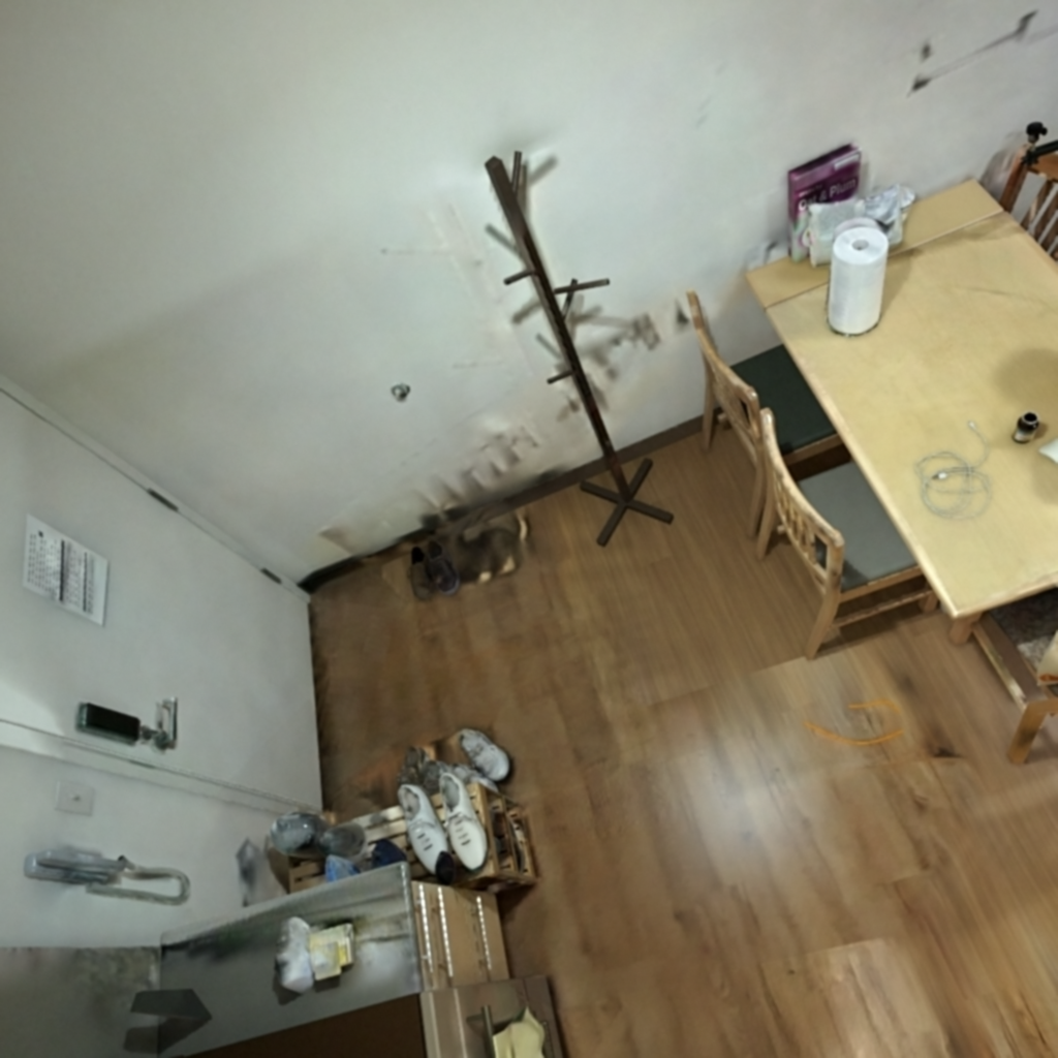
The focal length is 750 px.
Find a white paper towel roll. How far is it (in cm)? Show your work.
Pixel: (862, 276)
Edge pixels: (849, 336), (864, 217)
Span in pixels = √((864 − 849)² + (336 − 217)²) = 120 px
Physical span ≈ 33.2 cm
Distance from the camera = focal length × physical span ÷ span in pixels = 750 × 33.2 ÷ 120 = 207.5 cm
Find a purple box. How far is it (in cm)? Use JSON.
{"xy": [836, 183], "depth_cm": 223.6}
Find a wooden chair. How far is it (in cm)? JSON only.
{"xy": [845, 542], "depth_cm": 227.6}
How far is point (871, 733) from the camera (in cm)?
244.7
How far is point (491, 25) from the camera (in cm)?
168.6
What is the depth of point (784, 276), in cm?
244.4
